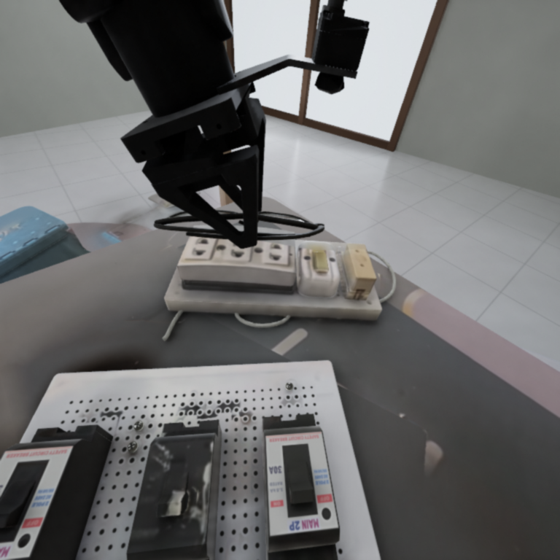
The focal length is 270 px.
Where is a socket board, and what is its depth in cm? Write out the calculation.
Location: (208, 262)
Edge pixels: (167, 289), (373, 269)
Span in pixels = sqrt((373 - 167)^2 + (289 - 269)^2) = 207 px
Real span: about 18.8 cm
Distance from the camera = focal length * real span / span in pixels = 270 * 18.8 / 207 = 24.5 cm
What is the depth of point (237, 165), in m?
0.15
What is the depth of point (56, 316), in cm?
23.5
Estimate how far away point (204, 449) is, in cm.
12.9
